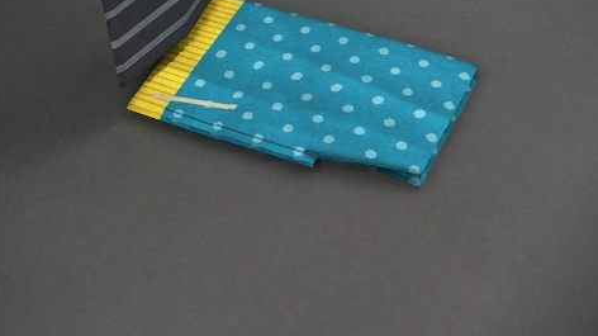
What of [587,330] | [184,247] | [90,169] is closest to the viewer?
[587,330]

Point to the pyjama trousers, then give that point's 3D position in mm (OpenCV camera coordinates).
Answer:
(293, 95), at (-5, -59, 794)

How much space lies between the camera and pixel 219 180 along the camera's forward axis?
2.506 feet

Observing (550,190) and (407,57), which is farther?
(407,57)

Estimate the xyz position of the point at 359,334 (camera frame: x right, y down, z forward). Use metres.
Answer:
(0.042, 0.115, 0.670)

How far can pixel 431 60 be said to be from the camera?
814 millimetres

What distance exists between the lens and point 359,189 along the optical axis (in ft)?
2.467

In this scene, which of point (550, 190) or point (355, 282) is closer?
point (355, 282)

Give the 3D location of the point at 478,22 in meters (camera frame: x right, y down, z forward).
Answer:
(0.160, -0.130, 0.868)

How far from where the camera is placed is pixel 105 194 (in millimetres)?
760

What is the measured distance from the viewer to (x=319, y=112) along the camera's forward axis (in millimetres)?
781

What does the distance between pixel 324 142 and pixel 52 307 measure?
0.239 m

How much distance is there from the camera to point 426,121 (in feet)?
2.529

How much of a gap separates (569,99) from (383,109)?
0.517 feet

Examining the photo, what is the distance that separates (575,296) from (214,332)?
254 mm

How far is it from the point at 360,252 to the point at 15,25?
0.402 m

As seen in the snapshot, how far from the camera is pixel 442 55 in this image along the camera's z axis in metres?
0.817

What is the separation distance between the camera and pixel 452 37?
0.856 metres
